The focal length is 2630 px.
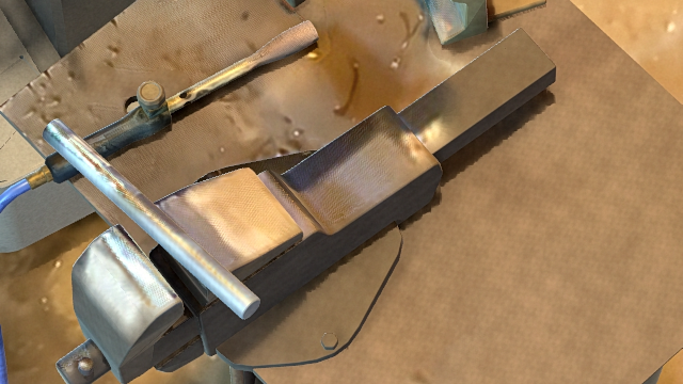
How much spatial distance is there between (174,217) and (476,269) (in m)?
0.316

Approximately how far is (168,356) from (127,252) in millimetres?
145

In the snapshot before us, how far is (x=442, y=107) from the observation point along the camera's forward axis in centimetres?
245.3

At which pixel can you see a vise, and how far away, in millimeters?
(329, 232), 2390 millimeters

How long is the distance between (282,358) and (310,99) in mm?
274

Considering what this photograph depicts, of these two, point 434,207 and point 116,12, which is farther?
point 116,12

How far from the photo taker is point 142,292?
7.434 feet

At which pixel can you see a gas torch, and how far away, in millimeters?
(114, 136), 2494 millimeters

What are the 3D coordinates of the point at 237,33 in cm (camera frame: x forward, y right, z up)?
(257.3, -10.2, 15.5)

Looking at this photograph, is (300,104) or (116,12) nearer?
(300,104)

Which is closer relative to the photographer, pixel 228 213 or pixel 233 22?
pixel 228 213

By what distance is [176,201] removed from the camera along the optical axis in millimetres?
2315

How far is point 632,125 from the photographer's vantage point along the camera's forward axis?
250.0 cm

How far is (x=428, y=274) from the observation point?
96.72 inches

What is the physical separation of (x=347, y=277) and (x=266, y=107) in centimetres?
20.3

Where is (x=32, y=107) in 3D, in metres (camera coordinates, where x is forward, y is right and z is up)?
(2.541, -0.299, 0.082)

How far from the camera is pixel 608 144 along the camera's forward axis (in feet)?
8.183

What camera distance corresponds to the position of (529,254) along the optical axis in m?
2.458

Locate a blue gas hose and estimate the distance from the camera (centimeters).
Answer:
(11, 195), 247.9 centimeters

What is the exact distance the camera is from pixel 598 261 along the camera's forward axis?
96.45 inches
